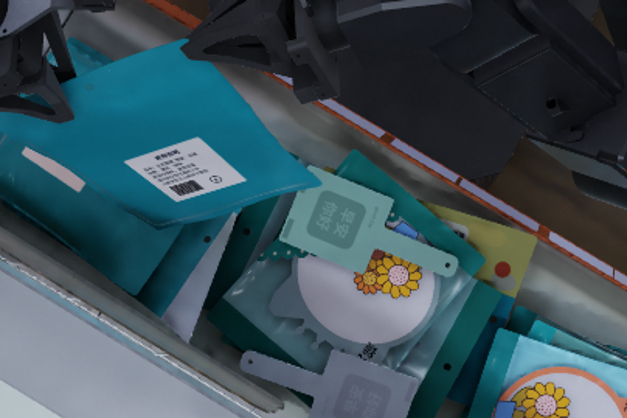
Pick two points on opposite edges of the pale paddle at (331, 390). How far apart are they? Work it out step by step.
Real size ≈ 17.3 cm
Edges: (242, 358), (405, 417)
Size in pixels = √((405 - 242)² + (417 - 358)²) = 173 px
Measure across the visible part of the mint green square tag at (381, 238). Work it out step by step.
Real size ≈ 17.5 cm
Edges: (293, 202), (456, 269)
Size in pixels = √((456 - 293)² + (269 - 202)²) = 176 px
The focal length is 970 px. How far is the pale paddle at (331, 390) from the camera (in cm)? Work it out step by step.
Distance = focal length × real size / size in pixels = 970 × 17.3 / 173 = 97.0 cm
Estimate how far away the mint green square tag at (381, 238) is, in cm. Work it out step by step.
Distance = focal length × real size / size in pixels = 970 × 17.5 / 176 = 96.4 cm
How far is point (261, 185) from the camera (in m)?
0.846
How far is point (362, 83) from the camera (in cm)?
172.1
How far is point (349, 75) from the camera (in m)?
1.722
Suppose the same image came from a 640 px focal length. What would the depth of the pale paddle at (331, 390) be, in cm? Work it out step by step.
Distance = focal length × real size / size in pixels = 640 × 17.3 / 173 = 64.0 cm
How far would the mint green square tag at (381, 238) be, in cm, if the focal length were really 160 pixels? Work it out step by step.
Distance = focal length × real size / size in pixels = 160 × 17.5 / 176 = 15.9 cm
